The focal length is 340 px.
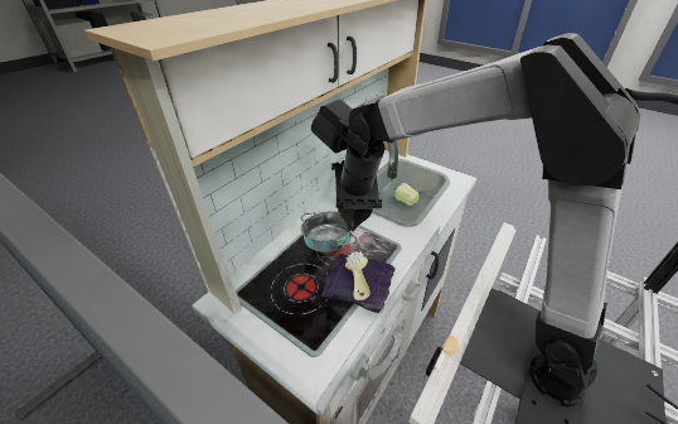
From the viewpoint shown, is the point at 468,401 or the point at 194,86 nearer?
the point at 194,86

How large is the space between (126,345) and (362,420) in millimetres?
645

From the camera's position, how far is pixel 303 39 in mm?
475

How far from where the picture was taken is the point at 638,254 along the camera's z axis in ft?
4.882

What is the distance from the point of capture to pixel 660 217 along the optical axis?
1665 mm

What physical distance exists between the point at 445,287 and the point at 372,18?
110.4 cm

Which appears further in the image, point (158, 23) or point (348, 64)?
point (348, 64)

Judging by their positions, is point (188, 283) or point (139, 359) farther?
point (188, 283)

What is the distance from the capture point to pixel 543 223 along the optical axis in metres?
1.652

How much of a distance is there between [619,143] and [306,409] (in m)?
0.658

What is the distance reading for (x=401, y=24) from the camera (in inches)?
26.59

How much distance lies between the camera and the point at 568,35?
0.953 feet

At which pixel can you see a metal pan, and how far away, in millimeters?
(333, 227), 696 millimeters

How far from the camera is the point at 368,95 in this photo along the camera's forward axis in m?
0.801

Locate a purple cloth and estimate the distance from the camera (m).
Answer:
(339,283), 0.612 m

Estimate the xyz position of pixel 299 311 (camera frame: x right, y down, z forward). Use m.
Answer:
(-0.064, 0.162, 0.589)

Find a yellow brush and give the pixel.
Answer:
(361, 260)

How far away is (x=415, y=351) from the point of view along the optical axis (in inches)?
47.19

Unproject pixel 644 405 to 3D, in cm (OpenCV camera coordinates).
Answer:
(42.1, 26.3, 45.8)

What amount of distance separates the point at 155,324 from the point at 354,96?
0.602 metres
